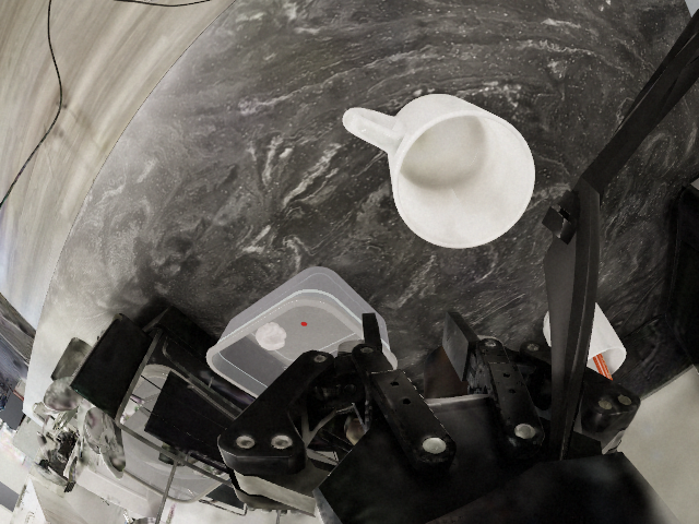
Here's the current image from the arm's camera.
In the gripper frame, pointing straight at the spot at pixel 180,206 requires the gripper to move up.
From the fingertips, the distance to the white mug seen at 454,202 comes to 3.9 inches.
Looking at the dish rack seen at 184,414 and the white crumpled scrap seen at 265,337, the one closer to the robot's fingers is the white crumpled scrap.
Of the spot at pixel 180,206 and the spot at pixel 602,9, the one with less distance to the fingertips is the spot at pixel 180,206.
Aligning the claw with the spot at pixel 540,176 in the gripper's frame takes 5.2 inches right and 3.5 inches up.
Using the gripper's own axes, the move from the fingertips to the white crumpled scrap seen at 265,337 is 4.9 inches left, 3.6 inches down and 6.1 inches forward.
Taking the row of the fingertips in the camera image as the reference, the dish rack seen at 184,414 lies below it.
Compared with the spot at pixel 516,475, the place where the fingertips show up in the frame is higher.
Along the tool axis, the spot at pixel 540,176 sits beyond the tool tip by 3.5 inches.
